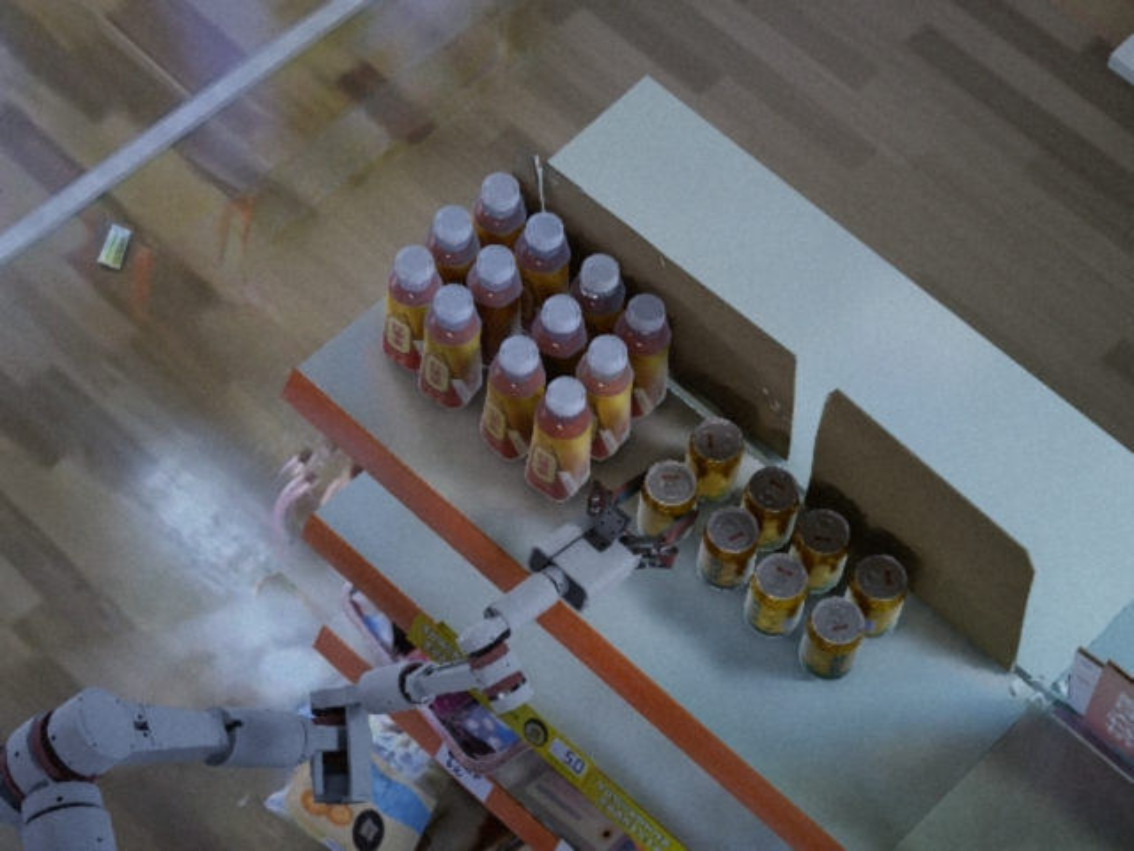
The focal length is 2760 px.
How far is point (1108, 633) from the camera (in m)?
3.146
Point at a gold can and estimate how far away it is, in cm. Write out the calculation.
Pixel: (879, 578)
Edges: (847, 587), (901, 605)
Size in the image = √((901 - 847)² + (605 - 587)²) = 57 px
Physical size ≈ 6.4 cm
Distance from the camera = focal length · physical size / size in the image = 2760 · 6.4 / 57 = 309.9 cm
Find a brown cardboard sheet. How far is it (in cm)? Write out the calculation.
Pixel: (844, 476)
Edges: (815, 441), (1023, 617)
Size in the image = √((1023 - 815)² + (617 - 441)²) = 272 px
Physical size ≈ 30.5 cm
Distance from the camera = focal length · physical size / size in the image = 2760 · 30.5 / 272 = 309.5 cm
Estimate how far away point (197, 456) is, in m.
4.695
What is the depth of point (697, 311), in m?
3.112
